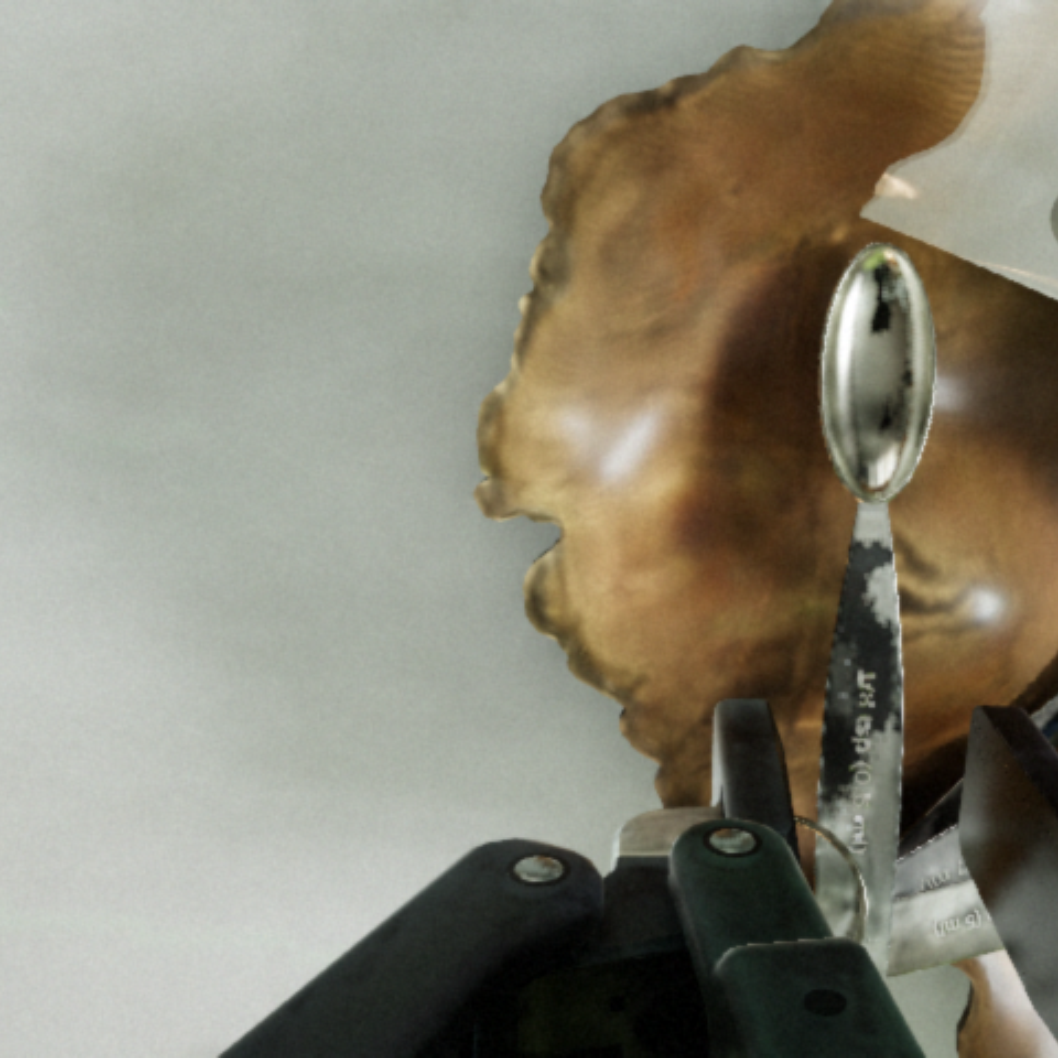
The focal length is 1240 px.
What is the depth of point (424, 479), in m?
0.25
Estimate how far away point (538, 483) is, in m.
0.20
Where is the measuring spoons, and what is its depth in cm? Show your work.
Pixel: (924, 895)
Endpoints: (833, 288), (910, 972)
Span in the image = √((910 - 833)² + (972 - 288)²) = 688 px
Real span ≈ 11.9 cm
Depth = focal length · real span / span in the image = 1240 · 11.9 / 688 = 21.4 cm
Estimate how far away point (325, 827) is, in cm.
26.6
